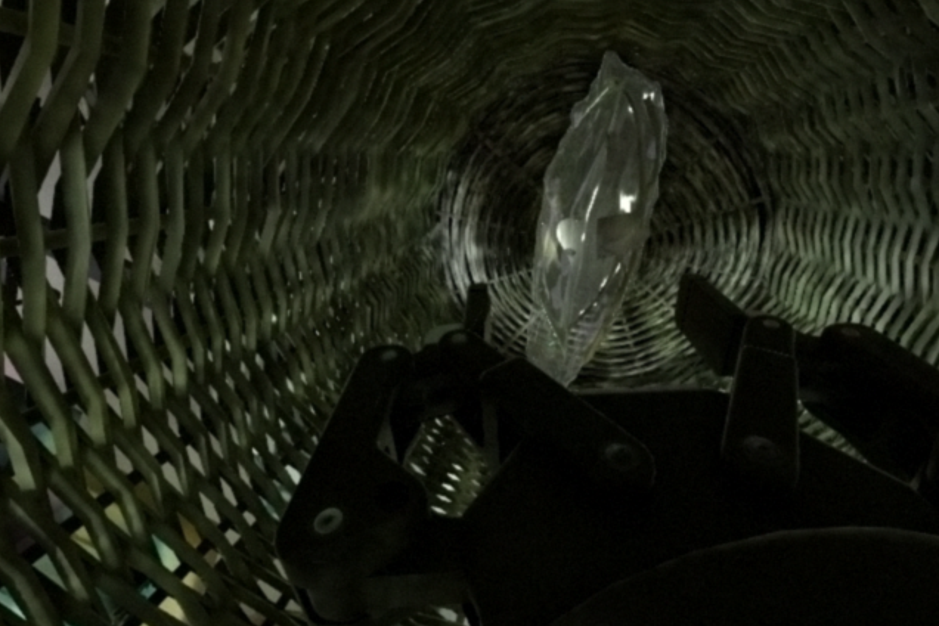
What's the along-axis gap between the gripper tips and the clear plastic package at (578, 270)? 19 millimetres.
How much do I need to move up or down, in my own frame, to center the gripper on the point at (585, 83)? Up 76 millimetres.
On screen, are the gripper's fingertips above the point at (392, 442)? Yes.
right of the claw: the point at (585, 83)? Yes.
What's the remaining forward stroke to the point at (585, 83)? 70 millimetres.
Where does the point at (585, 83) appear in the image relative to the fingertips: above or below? Above.
